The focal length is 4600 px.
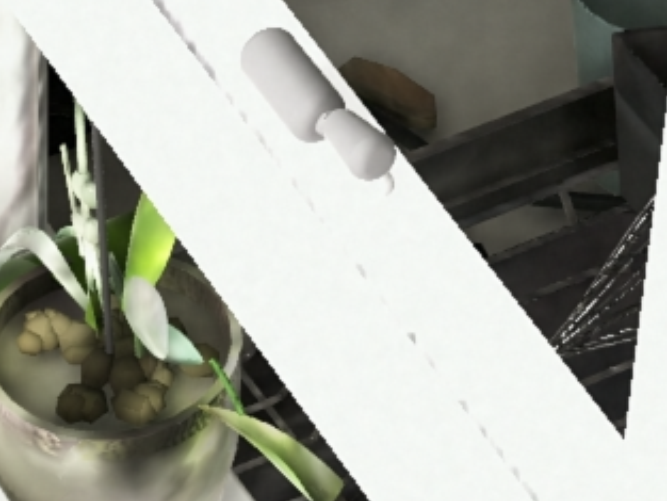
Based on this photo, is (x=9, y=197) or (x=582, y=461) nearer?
(x=582, y=461)

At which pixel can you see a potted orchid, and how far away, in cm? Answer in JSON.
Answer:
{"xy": [120, 352], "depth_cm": 174.5}

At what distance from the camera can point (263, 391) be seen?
221.4cm

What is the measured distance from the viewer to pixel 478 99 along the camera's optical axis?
94.15 inches

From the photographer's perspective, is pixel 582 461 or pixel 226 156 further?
pixel 226 156

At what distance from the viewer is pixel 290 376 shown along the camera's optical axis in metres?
1.276

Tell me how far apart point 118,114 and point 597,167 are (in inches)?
37.62

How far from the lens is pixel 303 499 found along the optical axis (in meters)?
2.121

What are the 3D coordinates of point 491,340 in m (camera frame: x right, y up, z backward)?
(0.043, -0.024, -1.256)

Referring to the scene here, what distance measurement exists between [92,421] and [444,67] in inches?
28.07

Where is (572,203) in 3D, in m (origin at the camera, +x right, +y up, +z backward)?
(0.121, 0.024, -2.328)

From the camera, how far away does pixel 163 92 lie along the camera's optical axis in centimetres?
132.8

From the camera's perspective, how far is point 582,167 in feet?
7.429

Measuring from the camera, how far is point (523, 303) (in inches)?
87.33

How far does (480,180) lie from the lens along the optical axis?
7.311ft

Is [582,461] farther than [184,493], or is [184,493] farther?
[184,493]

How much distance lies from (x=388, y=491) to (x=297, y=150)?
11.7cm

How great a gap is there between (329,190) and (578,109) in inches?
37.30
